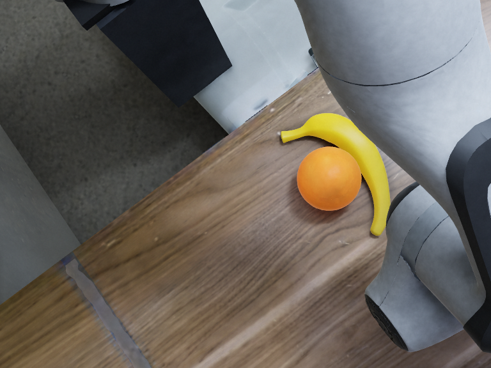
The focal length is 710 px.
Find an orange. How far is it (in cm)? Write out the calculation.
Location: (332, 178)
Opposite edges: (297, 178), (361, 178)
Size in the image = 361 - 297 = 64 px
Actual size ≈ 7.6 cm
Depth = focal length × actual size / size in the image = 710 × 7.6 / 64 = 84.3 cm
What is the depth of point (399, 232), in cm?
64.0
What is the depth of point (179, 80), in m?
1.32
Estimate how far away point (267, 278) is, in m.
0.89
